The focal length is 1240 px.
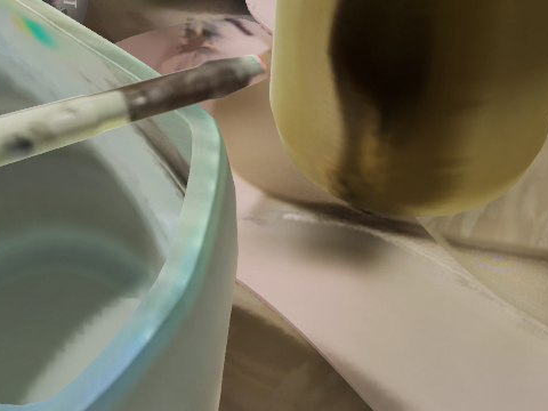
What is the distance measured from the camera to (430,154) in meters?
0.335

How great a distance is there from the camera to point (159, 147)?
0.296 m

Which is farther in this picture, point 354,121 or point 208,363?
point 354,121

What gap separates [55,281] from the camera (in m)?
0.335

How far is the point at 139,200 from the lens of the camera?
0.318m

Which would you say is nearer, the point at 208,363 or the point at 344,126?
the point at 208,363

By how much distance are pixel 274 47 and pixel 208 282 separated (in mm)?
125

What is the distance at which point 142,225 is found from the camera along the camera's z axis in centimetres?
32.2

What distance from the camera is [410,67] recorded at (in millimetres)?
316

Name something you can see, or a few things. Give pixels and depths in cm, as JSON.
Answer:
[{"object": "brush", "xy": [32, 138], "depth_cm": 24.9}]

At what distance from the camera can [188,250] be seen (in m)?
0.241

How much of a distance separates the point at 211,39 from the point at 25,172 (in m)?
0.110

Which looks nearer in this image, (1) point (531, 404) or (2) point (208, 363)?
(2) point (208, 363)

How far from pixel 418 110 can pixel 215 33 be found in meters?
0.116

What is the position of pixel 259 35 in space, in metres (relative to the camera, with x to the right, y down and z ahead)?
(-0.005, -0.057, 0.419)

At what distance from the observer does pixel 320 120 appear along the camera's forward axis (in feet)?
1.121

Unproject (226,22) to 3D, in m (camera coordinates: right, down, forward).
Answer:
(-0.016, -0.063, 0.424)

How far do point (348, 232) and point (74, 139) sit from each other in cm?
12.1
